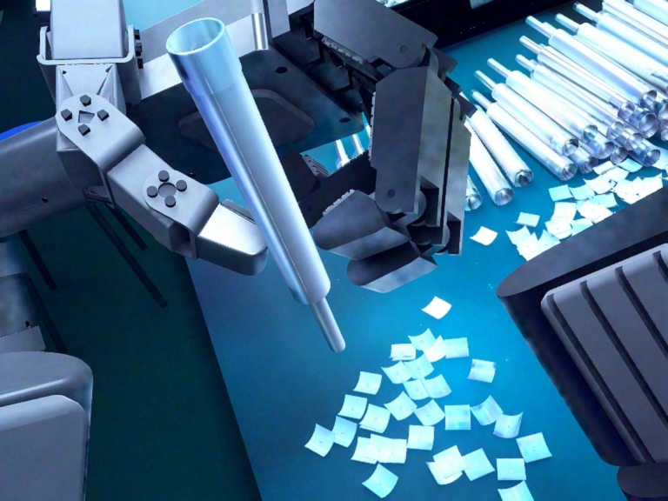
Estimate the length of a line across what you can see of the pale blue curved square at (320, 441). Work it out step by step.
True span ≈ 1.5 cm
Opposite edges: (314, 452), (327, 429)
Span in the image = √((327 - 314)² + (452 - 429)²) = 26 px
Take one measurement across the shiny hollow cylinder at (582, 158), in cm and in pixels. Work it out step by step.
True span ≈ 2.0 cm
Opposite edges: (575, 151), (593, 169)
Span in the image = √((593 - 575)² + (169 - 151)²) = 25 px
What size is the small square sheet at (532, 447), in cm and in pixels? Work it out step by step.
True span ≈ 1.4 cm
Opposite edges: (520, 451), (546, 444)
Span in the image = √((546 - 520)² + (451 - 444)²) = 27 px
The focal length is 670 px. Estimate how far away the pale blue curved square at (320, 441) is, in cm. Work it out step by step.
Distance = focal length × true span / span in the image = 670 × 1.5 / 26 = 38.7 cm
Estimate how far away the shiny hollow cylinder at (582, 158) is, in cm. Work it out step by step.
Distance = focal length × true span / span in the image = 670 × 2.0 / 25 = 53.6 cm
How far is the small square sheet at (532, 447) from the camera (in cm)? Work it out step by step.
Distance = focal length × true span / span in the image = 670 × 1.4 / 27 = 34.7 cm
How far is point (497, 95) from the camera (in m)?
0.582
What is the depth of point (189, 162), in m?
0.349
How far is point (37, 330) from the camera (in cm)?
42.1
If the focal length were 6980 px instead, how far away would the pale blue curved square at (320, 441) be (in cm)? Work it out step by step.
Distance = focal length × true span / span in the image = 6980 × 1.5 / 26 = 402.7 cm
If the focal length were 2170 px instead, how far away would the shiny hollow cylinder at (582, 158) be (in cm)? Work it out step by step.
Distance = focal length × true span / span in the image = 2170 × 2.0 / 25 = 173.6 cm
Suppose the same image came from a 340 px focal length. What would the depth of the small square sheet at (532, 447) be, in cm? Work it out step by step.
Distance = focal length × true span / span in the image = 340 × 1.4 / 27 = 17.6 cm
